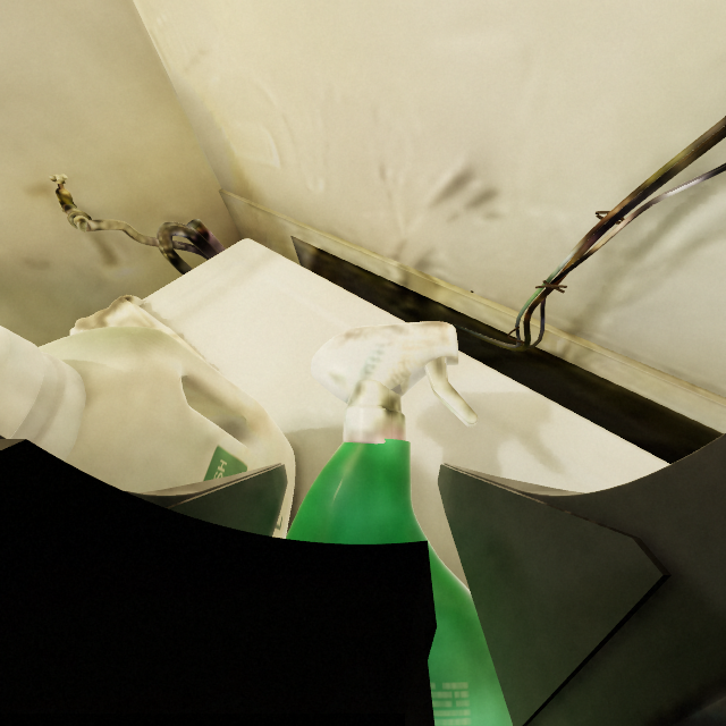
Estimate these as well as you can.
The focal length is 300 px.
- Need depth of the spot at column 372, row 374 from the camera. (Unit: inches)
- 6.2 in
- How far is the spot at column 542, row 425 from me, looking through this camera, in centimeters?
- 22.9 cm
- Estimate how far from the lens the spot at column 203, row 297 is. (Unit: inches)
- 15.7 in
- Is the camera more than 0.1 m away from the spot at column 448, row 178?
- yes
